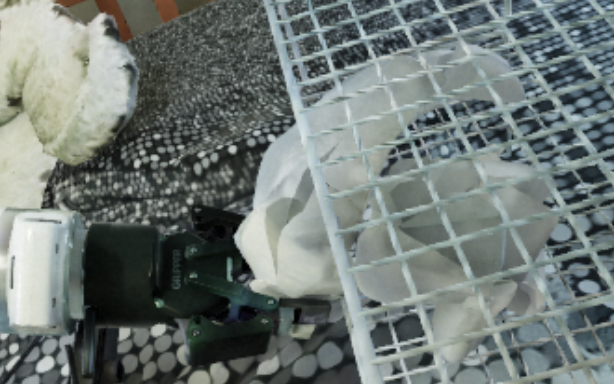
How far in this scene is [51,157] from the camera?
1.055 m

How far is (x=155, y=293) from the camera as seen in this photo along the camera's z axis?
1.561 ft

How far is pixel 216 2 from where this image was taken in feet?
4.366

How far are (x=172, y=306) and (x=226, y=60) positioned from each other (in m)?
0.753

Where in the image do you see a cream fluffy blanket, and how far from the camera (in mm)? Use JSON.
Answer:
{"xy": [62, 101], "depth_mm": 985}

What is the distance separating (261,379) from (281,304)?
9.44 inches

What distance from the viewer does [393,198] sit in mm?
418

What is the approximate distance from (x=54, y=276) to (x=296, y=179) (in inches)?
6.44

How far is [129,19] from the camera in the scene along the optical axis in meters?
1.513

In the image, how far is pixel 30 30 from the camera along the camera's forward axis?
1.086 meters

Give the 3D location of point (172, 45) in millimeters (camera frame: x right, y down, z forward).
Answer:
(-237, -248, 1260)

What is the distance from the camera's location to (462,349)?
1.495 feet

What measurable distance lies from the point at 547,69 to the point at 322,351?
1.691 ft

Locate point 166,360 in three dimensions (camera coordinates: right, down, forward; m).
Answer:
(-0.152, 0.181, 0.737)

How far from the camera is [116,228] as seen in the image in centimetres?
48.4
